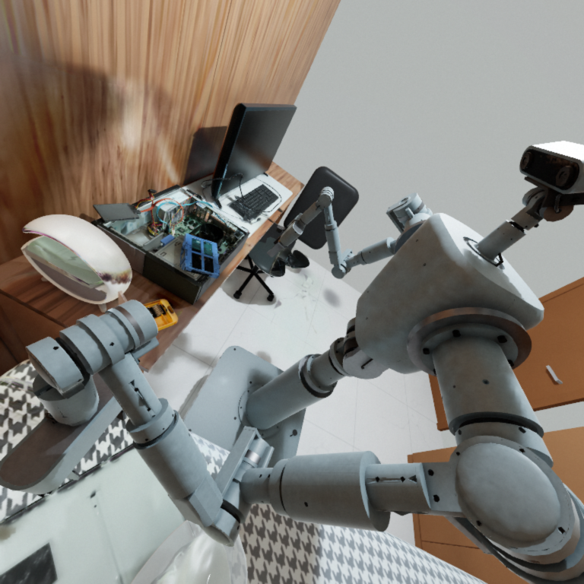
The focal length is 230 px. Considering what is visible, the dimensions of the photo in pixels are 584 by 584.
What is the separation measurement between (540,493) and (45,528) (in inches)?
32.85

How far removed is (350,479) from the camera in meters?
0.267

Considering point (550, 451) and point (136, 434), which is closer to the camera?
point (136, 434)

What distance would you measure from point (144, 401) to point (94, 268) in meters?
0.424

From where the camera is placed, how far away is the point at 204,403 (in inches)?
42.37

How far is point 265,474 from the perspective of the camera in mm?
364

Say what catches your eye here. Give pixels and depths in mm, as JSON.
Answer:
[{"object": "screwdriver bit case", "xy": [162, 318], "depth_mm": 729}, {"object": "optical drive", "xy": [165, 252], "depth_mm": 770}, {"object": "black monitor", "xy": [254, 132], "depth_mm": 1110}, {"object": "black keyboard", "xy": [264, 193], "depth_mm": 1518}]

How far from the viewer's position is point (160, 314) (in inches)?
28.49

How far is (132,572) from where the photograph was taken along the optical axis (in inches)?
19.82

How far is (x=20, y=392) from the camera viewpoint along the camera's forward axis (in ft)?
1.873

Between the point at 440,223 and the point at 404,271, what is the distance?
0.117 meters

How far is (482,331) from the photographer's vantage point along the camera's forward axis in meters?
0.341

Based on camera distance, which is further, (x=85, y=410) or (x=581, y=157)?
(x=581, y=157)

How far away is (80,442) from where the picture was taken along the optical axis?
0.290 metres

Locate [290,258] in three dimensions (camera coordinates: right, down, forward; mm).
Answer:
(-13, -236, 1627)

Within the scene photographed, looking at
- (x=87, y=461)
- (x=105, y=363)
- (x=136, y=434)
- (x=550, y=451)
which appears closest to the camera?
(x=105, y=363)

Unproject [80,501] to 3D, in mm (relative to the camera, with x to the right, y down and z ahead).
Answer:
(-474, 471, 524)

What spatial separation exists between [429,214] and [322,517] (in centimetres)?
81.4
